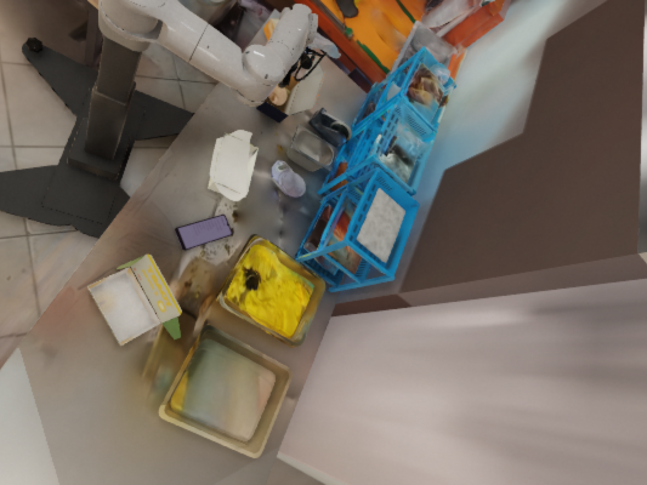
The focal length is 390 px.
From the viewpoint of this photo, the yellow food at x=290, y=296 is 4.2 ft away.
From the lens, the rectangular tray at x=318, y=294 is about 4.3 ft away.
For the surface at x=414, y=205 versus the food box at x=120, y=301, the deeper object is the surface at x=414, y=205.
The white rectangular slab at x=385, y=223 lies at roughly 4.0 ft from the camera.
